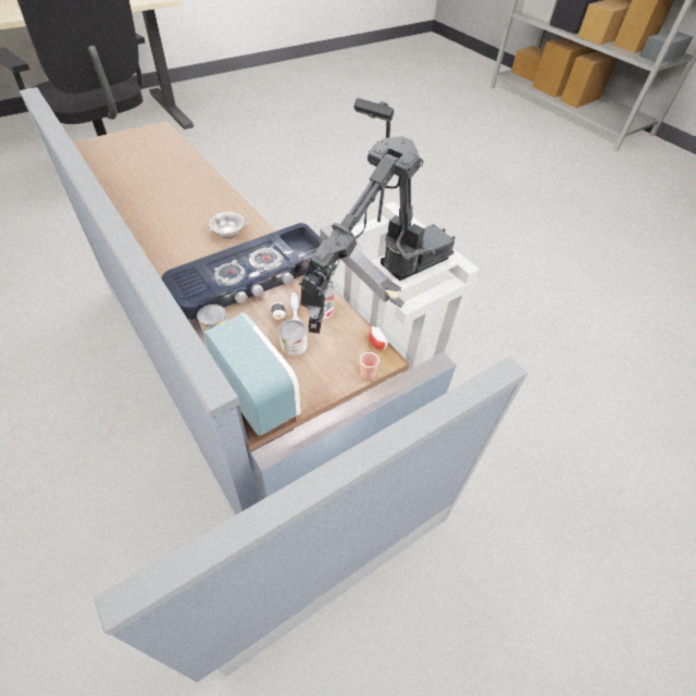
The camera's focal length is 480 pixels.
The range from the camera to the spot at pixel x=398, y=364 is 111.0 centimetres.
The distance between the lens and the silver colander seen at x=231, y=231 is 139.3 centimetres.
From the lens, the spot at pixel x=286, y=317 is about 119.1 centimetres away.
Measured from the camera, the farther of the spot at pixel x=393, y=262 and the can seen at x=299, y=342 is the spot at pixel x=393, y=262.
